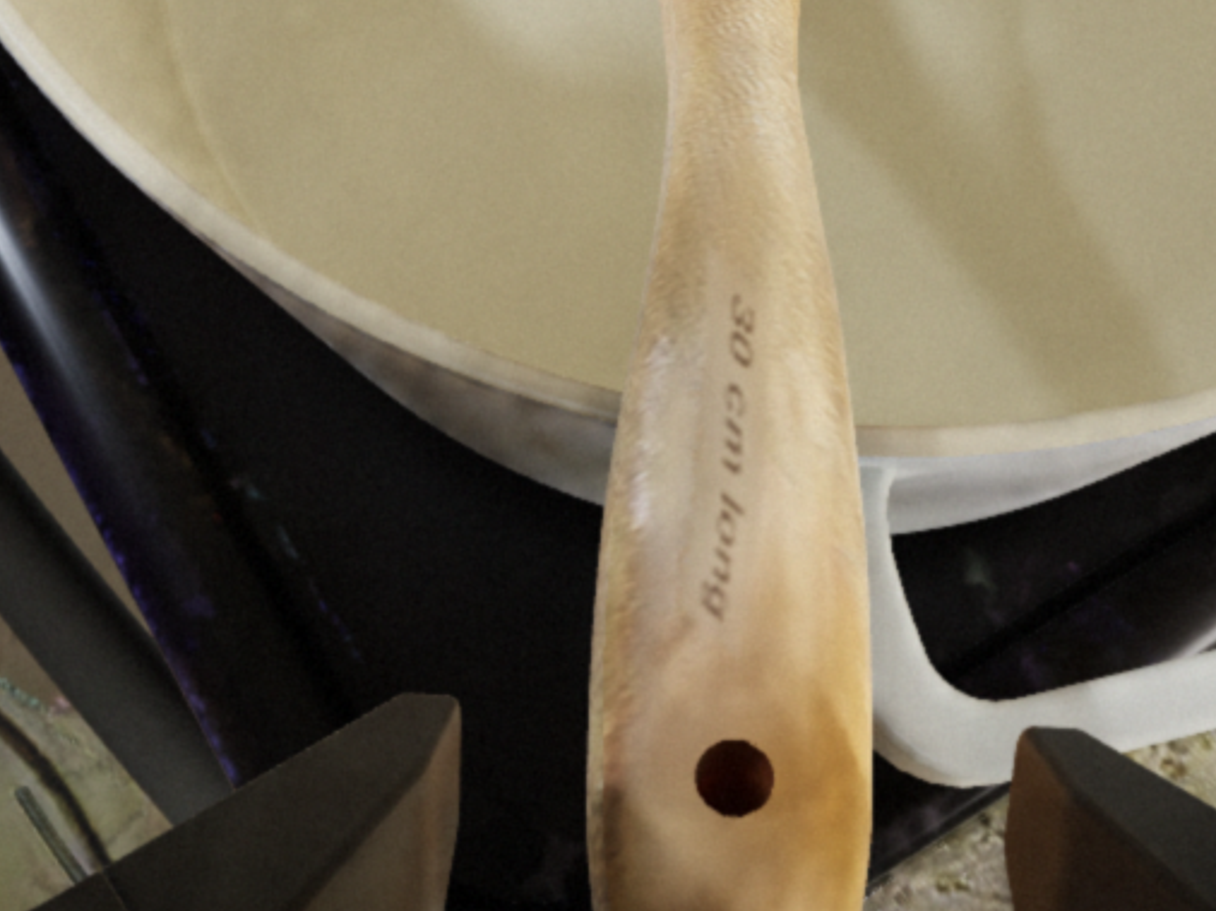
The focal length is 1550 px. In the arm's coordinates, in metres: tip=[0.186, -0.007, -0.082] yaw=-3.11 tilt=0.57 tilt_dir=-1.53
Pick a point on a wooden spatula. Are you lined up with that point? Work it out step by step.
Wooden spatula: pixel (767, 570)
Spot straight below the gripper: (726, 791)
Error right in the picture ~ 0.003 m
Error up in the picture ~ 0.017 m
Picture right, in the arm's axes = (cos(yaw), sin(yaw)) = (cos(-3.11), sin(-3.11)) = (-1.000, -0.032)
Picture up, in the arm's axes = (-sin(yaw), cos(yaw)) = (0.032, -1.000)
Move = error right * picture right + error up * picture up = 0.003 * (-1.000, -0.032) + 0.017 * (0.032, -1.000) = (-0.002, -0.017) m
Goal = tip + move = (0.186, -0.007) + (-0.002, -0.017) = (0.184, -0.024) m
Length of the move = sqrt((-0.002)**2 + (-0.017)**2) = 0.017 m
Lined up (within 0.02 m)? 0.017 < 0.02, so yes
